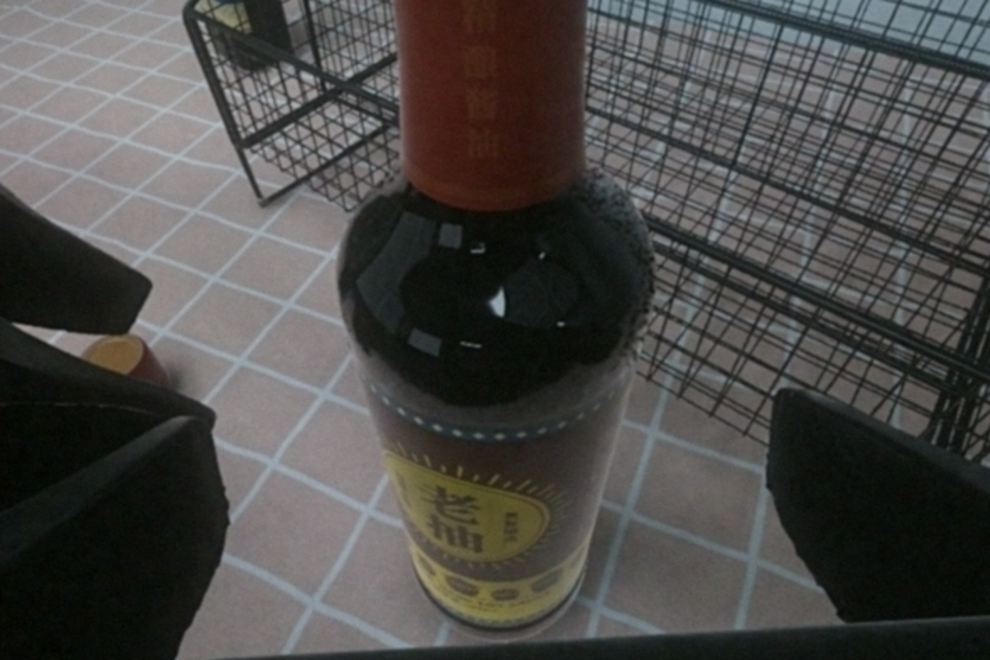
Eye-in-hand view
distance left right from fingers to pixel (669, 326)? I need it in mm. Roughly 94 mm to the right.
How far in front of the end effector tip, along its axis, is pixel (669, 326)? I need it in mm. 181 mm more.
